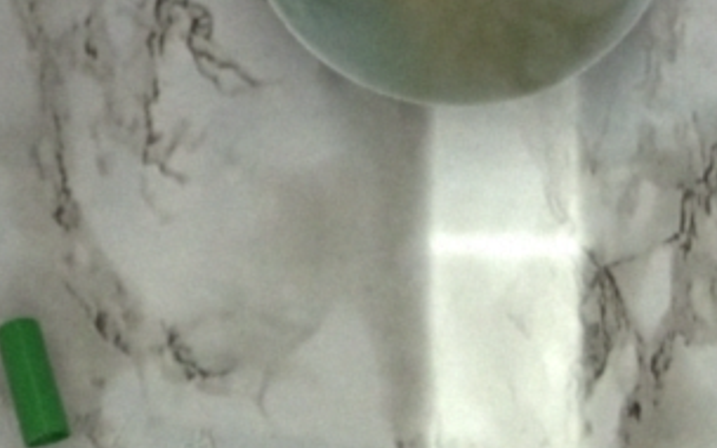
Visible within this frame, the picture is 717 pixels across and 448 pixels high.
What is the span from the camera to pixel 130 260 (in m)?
0.866

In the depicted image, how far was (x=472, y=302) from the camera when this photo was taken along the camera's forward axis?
0.866m

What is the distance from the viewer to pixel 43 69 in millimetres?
882

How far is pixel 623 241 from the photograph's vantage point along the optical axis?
0.873 meters

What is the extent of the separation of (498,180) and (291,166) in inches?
2.10

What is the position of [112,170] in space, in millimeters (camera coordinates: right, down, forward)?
(-63, -14, 874)

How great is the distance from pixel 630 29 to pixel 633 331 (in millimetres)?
82

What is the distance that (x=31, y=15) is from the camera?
0.887 meters

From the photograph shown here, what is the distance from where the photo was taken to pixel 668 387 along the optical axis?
86.0cm

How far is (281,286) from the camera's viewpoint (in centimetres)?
86.5

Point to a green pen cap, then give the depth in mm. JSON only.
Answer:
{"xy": [34, 359], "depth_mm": 845}

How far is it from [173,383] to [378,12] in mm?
110

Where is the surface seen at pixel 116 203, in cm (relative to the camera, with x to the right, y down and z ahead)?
(-6.2, -0.5, 87.1)

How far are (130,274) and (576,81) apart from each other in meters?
0.126

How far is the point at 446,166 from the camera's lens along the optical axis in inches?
34.55
